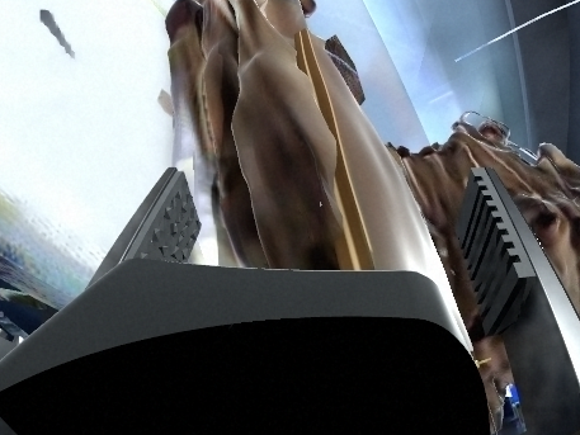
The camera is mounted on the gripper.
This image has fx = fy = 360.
[request] How far from the camera would you say the spot at (177, 43) is?
[reply] roughly 34.9 centimetres
[request] Which is farther out, the spot at (556, 169) or the spot at (281, 242)?
[reply] the spot at (556, 169)
[request] Which has the lower depth value, the spot at (183, 223) or the spot at (548, 244)?
[reply] the spot at (183, 223)
[request] Is the separation between the spot at (476, 265) and the camera under 10 centimetres?
[reply] yes
[request] Tell me the distance from the viewpoint to the spot at (465, 232).
[reply] roughly 9.2 centimetres
